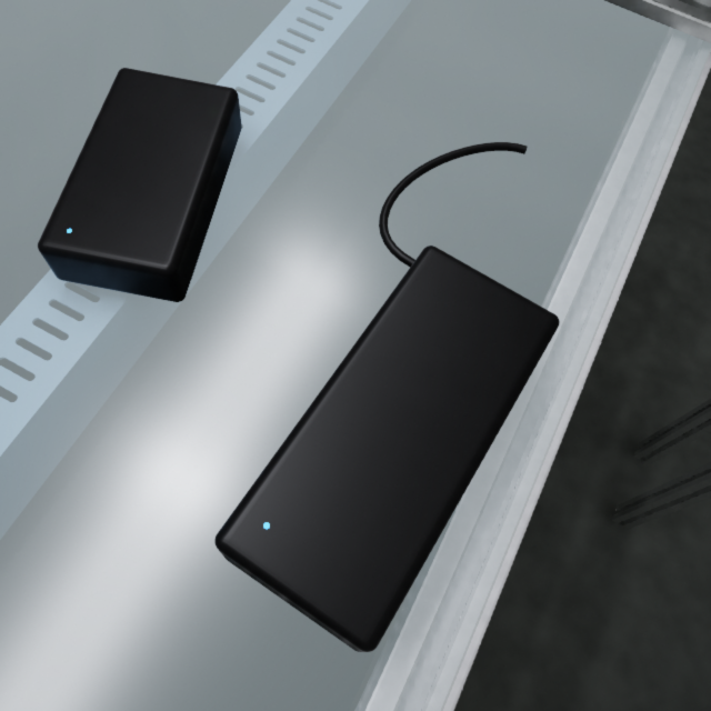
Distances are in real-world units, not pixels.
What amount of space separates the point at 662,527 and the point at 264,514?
1029mm

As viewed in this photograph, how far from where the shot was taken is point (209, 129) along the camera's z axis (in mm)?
299

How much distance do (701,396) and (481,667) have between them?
0.630 meters

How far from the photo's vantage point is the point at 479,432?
0.238 meters

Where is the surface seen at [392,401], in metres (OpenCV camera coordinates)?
(0.014, 0.017, 0.241)

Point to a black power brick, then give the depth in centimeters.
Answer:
(371,419), 23.7 centimeters

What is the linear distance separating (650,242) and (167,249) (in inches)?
49.50

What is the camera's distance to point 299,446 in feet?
0.757

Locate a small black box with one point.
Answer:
(116, 239)

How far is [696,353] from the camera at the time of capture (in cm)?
120.9

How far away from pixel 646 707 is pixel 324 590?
96.7 centimetres

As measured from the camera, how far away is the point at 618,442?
1.122 meters

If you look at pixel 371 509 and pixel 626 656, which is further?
pixel 626 656

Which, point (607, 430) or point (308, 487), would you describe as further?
point (607, 430)

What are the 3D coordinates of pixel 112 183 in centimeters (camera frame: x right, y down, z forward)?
(-10.7, -7.6, 28.2)

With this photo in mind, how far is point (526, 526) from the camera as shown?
0.266 m

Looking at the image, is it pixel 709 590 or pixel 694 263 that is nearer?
pixel 709 590

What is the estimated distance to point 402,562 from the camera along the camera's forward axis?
0.217 meters

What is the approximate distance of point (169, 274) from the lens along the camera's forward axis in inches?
10.57
